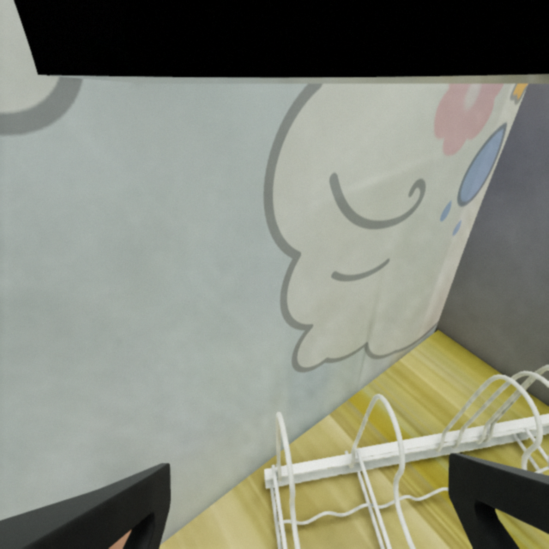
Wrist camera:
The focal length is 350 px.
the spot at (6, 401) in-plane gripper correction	13.3 centimeters to the left, 0.5 centimeters up
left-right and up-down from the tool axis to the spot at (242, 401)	3.8 centimeters to the left, 5.0 centimeters down
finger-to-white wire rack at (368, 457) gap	30.7 centimeters
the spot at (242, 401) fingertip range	18.9 centimeters
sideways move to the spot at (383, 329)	11.5 centimeters to the right
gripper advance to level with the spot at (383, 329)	29.7 centimeters
